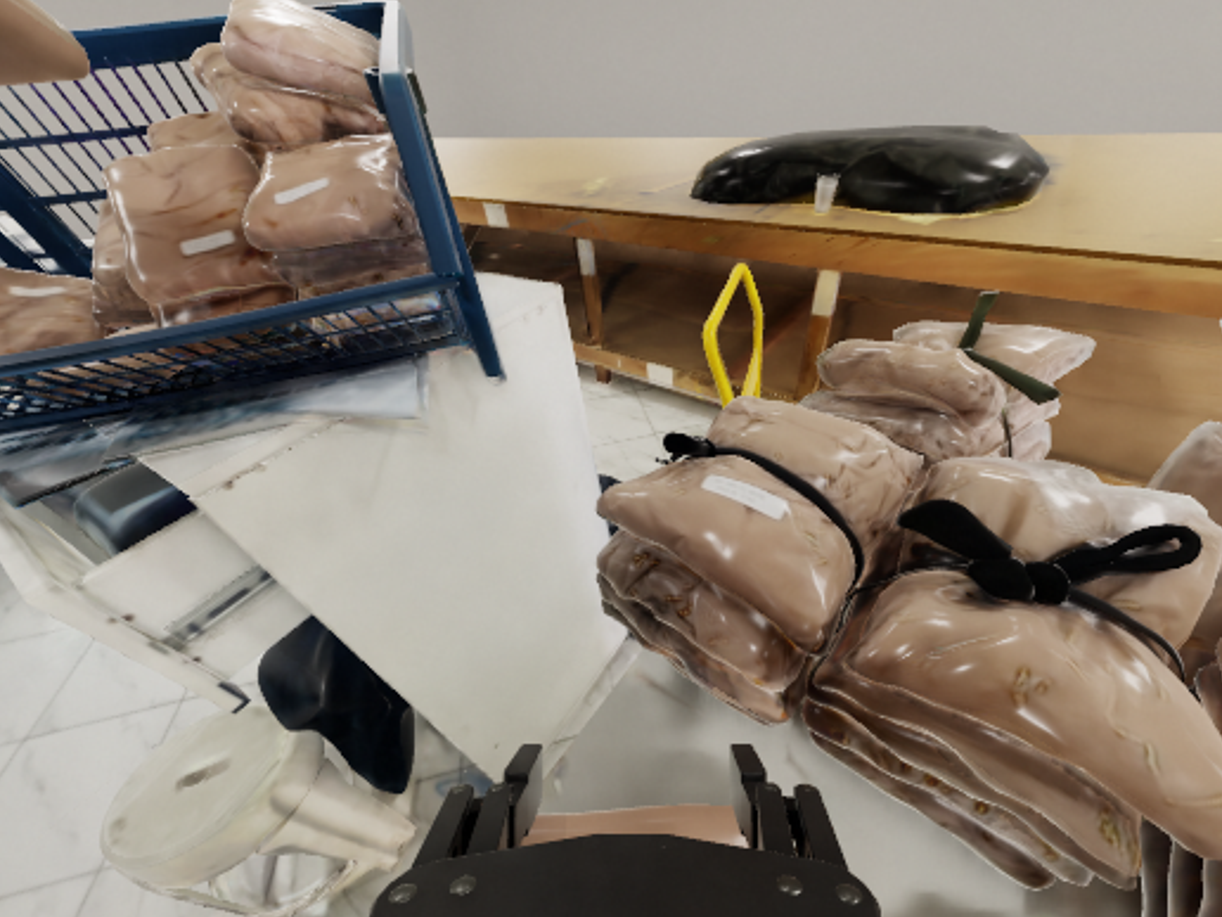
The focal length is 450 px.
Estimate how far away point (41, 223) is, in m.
0.54
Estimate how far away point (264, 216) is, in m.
0.36
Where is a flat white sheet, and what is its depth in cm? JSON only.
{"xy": [204, 425], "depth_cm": 43.9}
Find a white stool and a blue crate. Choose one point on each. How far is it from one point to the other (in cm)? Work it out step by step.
White stool: pixel (190, 816), depth ≈ 75.9 cm
Blue crate: pixel (432, 188), depth ≈ 35.8 cm
Gap across the image ≈ 96.4 cm
Depth gap = 75.9 - 35.8 = 40.1 cm
Total distance = √(gap across the image² + depth gap²) = √(96.4² + 40.1²) = 104.4 cm
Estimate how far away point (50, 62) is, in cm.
24.5
